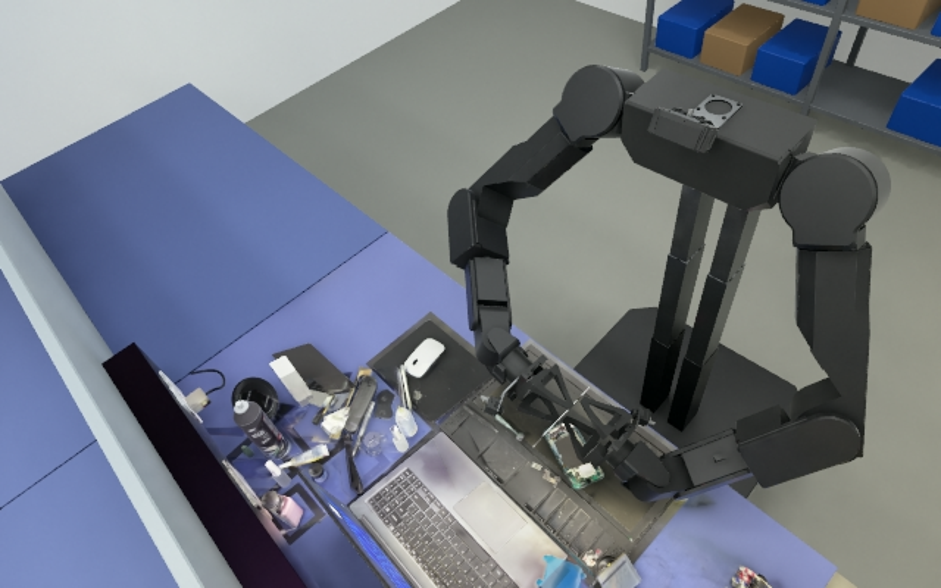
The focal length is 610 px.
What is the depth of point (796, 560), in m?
1.075
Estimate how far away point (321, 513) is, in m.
1.238
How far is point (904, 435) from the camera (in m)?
1.924
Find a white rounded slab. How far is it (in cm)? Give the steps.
Location: (424, 357)
Edges: (410, 373), (438, 341)
Size in the image = √((438 − 410)² + (373 − 341)²) = 43 px
Physical size ≈ 10.0 cm
Depth = focal length × physical size / size in the image = 610 × 10.0 / 43 = 141.9 cm
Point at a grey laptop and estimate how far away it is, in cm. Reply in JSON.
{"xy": [402, 515], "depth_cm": 118.7}
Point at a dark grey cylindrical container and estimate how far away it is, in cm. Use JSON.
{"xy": [263, 440], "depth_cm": 126.2}
